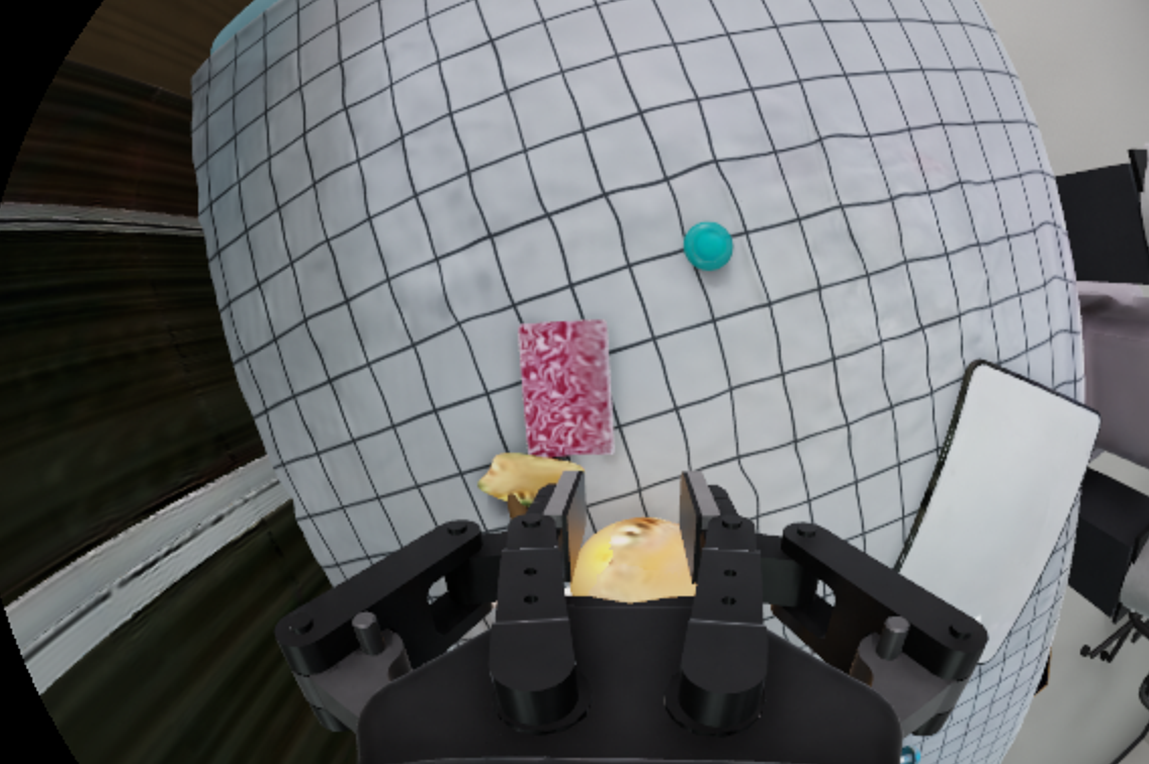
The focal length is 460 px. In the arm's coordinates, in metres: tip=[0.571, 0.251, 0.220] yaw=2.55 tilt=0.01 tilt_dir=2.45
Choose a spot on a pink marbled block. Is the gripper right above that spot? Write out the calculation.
Pink marbled block: pixel (563, 401)
Spot straight below the gripper: (631, 406)
Error right in the image ≈ -0.043 m
Error up in the image ≈ 0.003 m
Image right, in the arm's axes = (cos(yaw), sin(yaw)) = (cos(2.55), sin(2.55)) = (-0.830, 0.558)
Image up, in the arm's axes = (-sin(yaw), cos(yaw)) = (-0.558, -0.830)
Move = error right × image right + error up × image up = -0.043 × (-0.830, 0.558) + 0.003 × (-0.558, -0.830) = (0.034, -0.026) m
New position = tip + move = (0.571, 0.251) + (0.034, -0.026) = (0.605, 0.225) m
Distance to move = √(0.034² + (-0.026)²) = 0.043 m
Lined up (within 0.02 m)? 0.043 ≥ 0.02, so no
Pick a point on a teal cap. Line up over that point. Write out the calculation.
Teal cap: pixel (717, 247)
Spot straight below the gripper: (631, 406)
Error right in the image ≈ 0.050 m
Error up in the image ≈ 0.100 m
Image right, in the arm's axes = (cos(yaw), sin(yaw)) = (cos(2.55), sin(2.55)) = (-0.830, 0.558)
Image up, in the arm's axes = (-sin(yaw), cos(yaw)) = (-0.558, -0.830)
Move = error right × image right + error up × image up = 0.050 × (-0.830, 0.558) + 0.100 × (-0.558, -0.830) = (-0.097, -0.055) m
New position = tip + move = (0.571, 0.251) + (-0.097, -0.055) = (0.474, 0.196) m
Distance to move = √((-0.097)² + (-0.055)²) = 0.112 m
Lined up before moving (within 0.02 m)? 0.112 ≥ 0.02, so no
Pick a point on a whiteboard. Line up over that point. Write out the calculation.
Whiteboard: pixel (1008, 453)
Spot straight below the gripper: (631, 406)
Error right in the image ≈ 0.317 m
Error up in the image ≈ -0.039 m
Image right, in the arm's axes = (cos(yaw), sin(yaw)) = (cos(2.55), sin(2.55)) = (-0.830, 0.558)
Image up, in the arm's axes = (-sin(yaw), cos(yaw)) = (-0.558, -0.830)
Move = error right × image right + error up × image up = 0.317 × (-0.830, 0.558) + (-0.039) × (-0.558, -0.830) = (-0.241, 0.209) m
New position = tip + move = (0.571, 0.251) + (-0.241, 0.209) = (0.330, 0.460) m
Distance to move = √((-0.241)² + 0.209²) = 0.319 m
Lined up before moving (within 0.02 m)? 0.319 ≥ 0.02, so no
